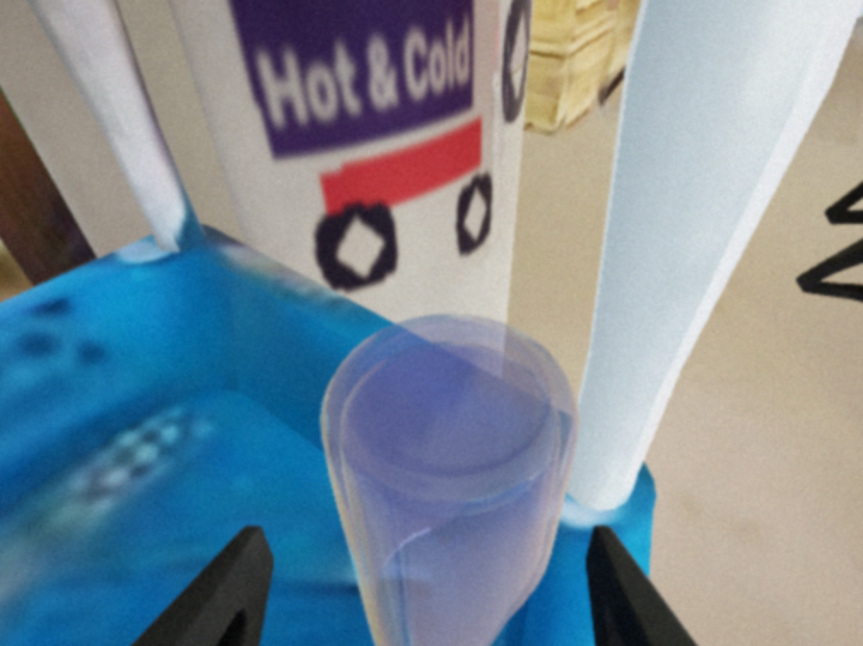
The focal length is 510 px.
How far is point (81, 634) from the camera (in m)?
0.206
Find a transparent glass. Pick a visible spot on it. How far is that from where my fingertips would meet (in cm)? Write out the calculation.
Where the fingertips would meet: at (428, 540), depth ≈ 11.1 cm
Transparent glass: at (450, 496), depth ≈ 10.3 cm
Ahead = object depth - fingertip depth = 10.3 - 11.1 = -0.8 cm
Right of the fingertips ≈ 0.5 cm
Down from the fingertips ≈ -1.2 cm
Straight-line distance = √(ahead² + right² + down²) = √((-0.8)² + 0.5² + (-1.2)²) = 1.5 cm
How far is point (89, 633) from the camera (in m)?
0.206
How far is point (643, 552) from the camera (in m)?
0.161
